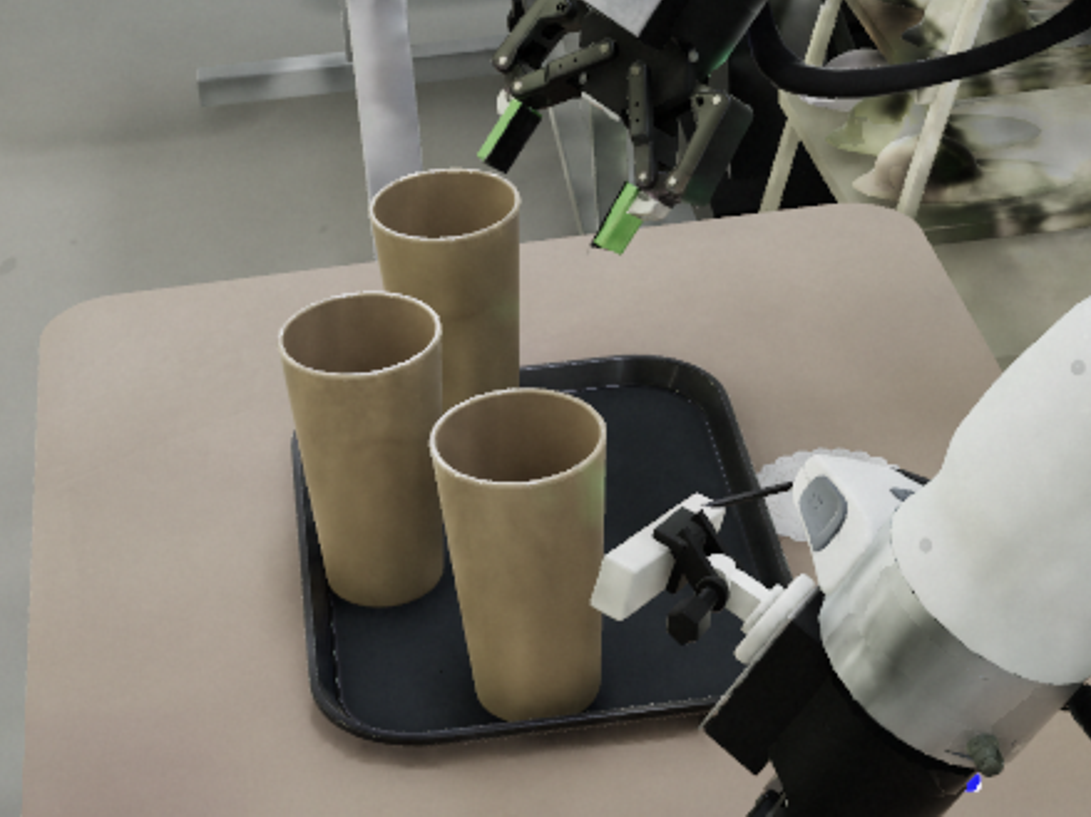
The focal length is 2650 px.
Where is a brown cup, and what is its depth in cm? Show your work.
Position in the image: (369, 338)
Endpoints: (350, 293), (415, 598)
Size in the image = sqrt((415 - 350)^2 + (598 - 293)^2) = 312 px
Physical size: about 17.4 cm
Depth = focal length * physical size / size in the image = 2650 * 17.4 / 312 = 147.8 cm
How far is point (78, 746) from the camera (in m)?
1.397
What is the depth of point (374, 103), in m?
3.167
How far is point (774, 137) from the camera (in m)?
3.325
